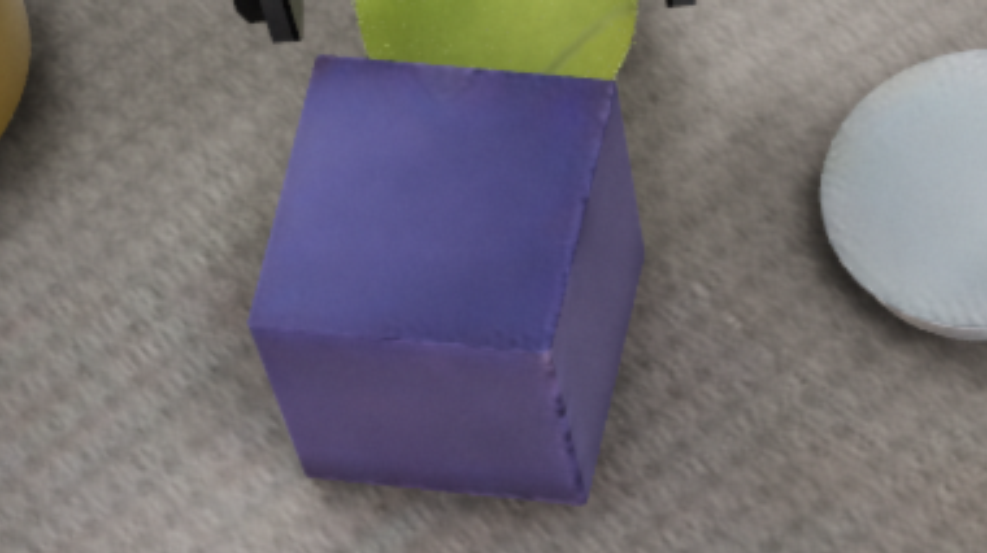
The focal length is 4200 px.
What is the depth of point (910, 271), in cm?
96.8
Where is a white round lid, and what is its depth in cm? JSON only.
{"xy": [949, 177], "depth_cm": 97.9}
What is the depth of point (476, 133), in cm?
92.7
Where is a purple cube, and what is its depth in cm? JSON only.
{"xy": [372, 318], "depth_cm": 90.4}
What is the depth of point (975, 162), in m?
0.980
